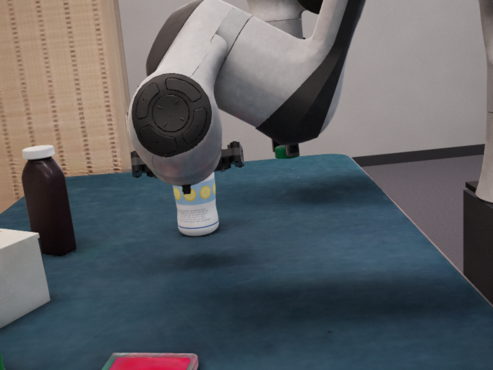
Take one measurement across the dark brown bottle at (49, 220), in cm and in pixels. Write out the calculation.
True span ~ 14.6 cm
Edge pixels: (39, 158), (56, 256)
Span in the image = sqrt((56 - 39)**2 + (256 - 158)**2) = 99 px
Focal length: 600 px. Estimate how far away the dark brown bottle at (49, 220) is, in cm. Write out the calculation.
Depth = focal length * true span / span in the image = 600 * 14.6 / 99 = 88.5 cm
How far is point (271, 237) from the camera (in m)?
0.887
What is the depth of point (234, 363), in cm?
55.6
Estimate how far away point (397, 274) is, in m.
0.720
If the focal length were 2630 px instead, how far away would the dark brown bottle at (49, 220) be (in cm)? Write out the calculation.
Depth = focal length * true span / span in the image = 2630 * 14.6 / 99 = 387.9 cm
